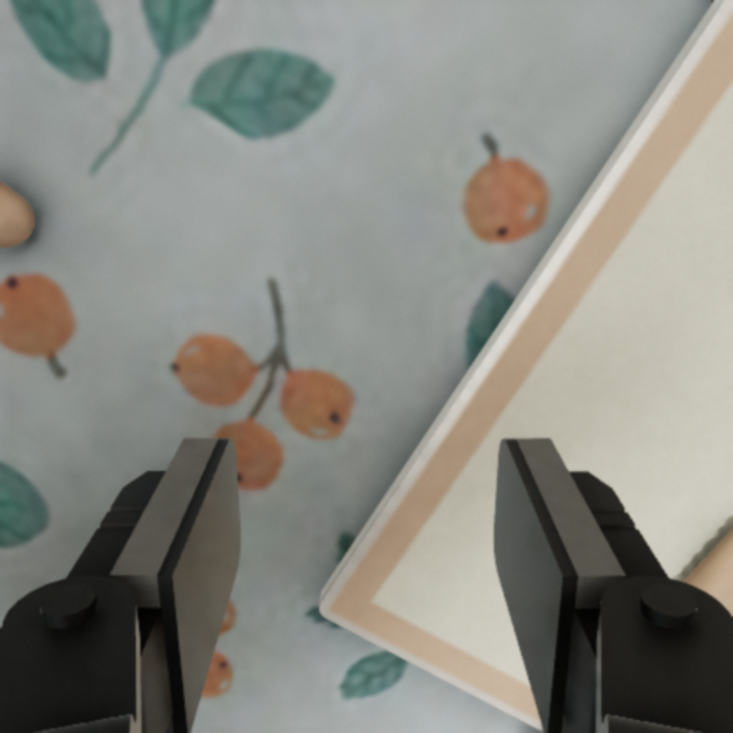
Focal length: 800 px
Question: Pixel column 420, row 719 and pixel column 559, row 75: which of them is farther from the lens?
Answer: pixel column 420, row 719

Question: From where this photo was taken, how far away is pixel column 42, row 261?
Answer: ~22.0 cm

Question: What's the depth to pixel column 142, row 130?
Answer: ~20.8 cm

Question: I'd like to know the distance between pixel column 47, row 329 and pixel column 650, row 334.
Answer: ~16.7 cm

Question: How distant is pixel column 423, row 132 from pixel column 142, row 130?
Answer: ~7.3 cm

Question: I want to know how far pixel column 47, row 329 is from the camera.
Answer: ~22.7 cm

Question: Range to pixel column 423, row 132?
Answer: ~20.7 cm

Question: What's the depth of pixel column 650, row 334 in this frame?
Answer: ~21.6 cm

